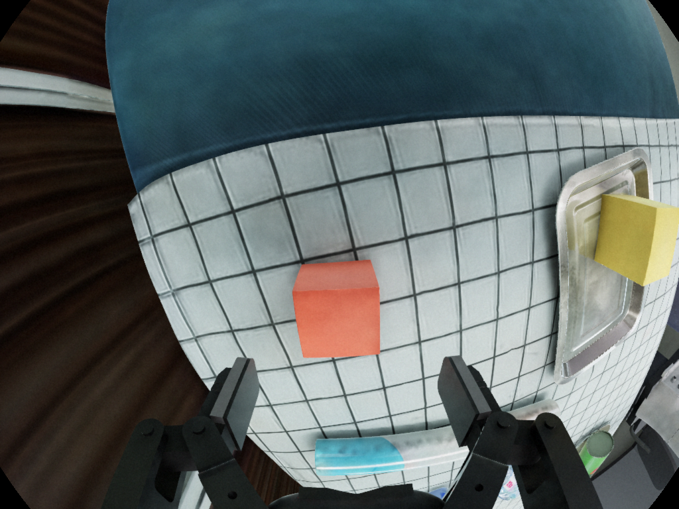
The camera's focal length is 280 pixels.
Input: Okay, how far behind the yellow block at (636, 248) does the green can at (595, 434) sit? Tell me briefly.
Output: 6.3 inches more distance.
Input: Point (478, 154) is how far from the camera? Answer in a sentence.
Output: I'd estimate 6.9 inches.
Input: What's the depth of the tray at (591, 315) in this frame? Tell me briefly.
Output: About 8.6 inches from the camera.
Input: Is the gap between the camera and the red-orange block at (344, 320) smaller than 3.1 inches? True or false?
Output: False
